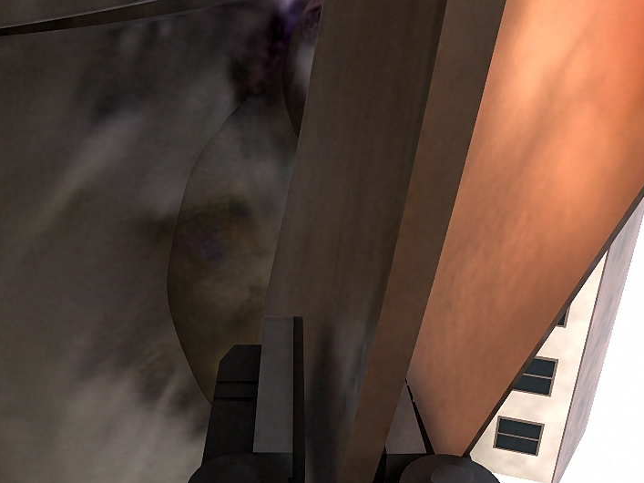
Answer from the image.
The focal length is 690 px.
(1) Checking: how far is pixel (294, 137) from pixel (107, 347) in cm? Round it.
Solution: 21 cm
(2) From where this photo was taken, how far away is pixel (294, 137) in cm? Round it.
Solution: 49 cm
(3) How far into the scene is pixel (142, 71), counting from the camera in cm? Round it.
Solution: 41 cm
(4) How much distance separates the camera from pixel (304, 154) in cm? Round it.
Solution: 19 cm
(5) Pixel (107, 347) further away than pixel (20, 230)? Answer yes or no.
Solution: yes
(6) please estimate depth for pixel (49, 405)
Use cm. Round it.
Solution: 52 cm
